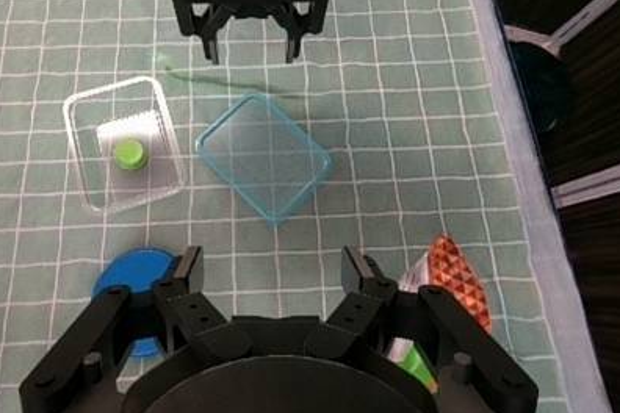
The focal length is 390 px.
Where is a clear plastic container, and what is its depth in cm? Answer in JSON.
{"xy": [104, 111], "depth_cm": 46.3}
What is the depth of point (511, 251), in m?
0.441
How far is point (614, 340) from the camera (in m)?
0.746
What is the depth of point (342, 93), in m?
0.495
